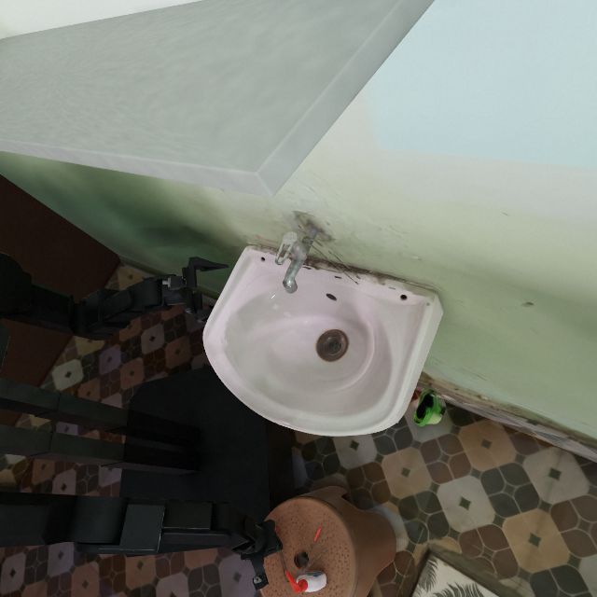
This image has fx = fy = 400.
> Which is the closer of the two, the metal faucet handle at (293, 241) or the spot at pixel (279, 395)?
The metal faucet handle at (293, 241)
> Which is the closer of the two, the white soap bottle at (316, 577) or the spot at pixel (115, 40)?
The spot at pixel (115, 40)
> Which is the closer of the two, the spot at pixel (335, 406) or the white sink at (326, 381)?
The spot at pixel (335, 406)
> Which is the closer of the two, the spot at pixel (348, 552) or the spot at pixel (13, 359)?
The spot at pixel (348, 552)
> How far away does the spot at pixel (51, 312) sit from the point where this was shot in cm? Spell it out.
Ninety-two centimetres
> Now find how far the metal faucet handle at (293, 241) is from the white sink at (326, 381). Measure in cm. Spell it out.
Thirty-four centimetres
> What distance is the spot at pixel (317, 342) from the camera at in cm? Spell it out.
Eighty-nine centimetres
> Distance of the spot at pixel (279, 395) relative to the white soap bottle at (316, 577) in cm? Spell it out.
Fifty-three centimetres
